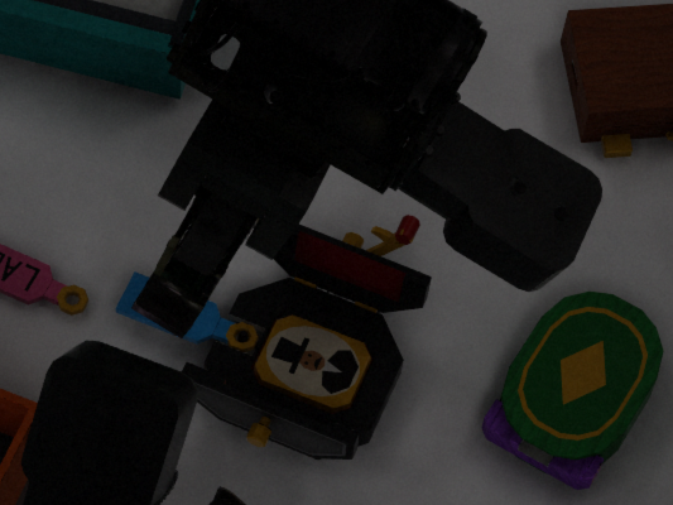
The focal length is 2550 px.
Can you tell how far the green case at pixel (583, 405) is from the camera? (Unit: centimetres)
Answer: I'd estimate 117.9 centimeters.
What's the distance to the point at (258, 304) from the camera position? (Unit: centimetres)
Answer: The point at (258, 304) sits about 120.0 centimeters away.
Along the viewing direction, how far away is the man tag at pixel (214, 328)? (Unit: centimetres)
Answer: It's roughly 119.3 centimeters from the lens.
